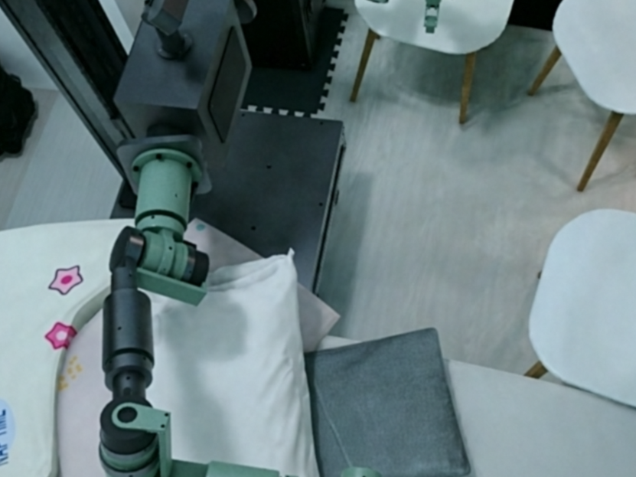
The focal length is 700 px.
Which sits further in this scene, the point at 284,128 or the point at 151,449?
the point at 284,128

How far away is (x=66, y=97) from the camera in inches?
58.98

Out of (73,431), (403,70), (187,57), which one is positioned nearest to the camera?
(187,57)

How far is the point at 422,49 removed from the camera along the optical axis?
2460 millimetres

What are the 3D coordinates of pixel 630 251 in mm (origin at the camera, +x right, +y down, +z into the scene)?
(730, 30, 1644)

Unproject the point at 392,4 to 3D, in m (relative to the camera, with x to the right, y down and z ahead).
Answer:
(0.214, -0.675, 2.005)

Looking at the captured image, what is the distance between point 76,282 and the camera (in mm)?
1596

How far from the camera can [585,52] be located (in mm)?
1900

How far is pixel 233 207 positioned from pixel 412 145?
0.733 meters

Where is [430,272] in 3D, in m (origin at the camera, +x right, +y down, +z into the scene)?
(0.340, 0.102, 2.121)

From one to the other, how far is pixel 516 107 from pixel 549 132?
0.138 m

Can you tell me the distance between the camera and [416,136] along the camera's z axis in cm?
231.8

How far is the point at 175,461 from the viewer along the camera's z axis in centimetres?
94.4

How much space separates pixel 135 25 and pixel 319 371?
129.9 centimetres

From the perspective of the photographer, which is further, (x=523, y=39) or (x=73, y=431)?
(x=523, y=39)

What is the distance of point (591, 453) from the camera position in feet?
4.756

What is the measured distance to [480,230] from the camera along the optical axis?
85.08 inches

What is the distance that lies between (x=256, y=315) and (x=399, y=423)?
36.2 cm

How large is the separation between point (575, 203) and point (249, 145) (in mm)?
1023

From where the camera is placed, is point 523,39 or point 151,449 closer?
point 151,449

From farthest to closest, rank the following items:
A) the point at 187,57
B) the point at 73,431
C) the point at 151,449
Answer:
the point at 73,431 > the point at 187,57 > the point at 151,449

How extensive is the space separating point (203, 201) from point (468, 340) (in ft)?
2.792

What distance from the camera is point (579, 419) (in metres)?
1.476
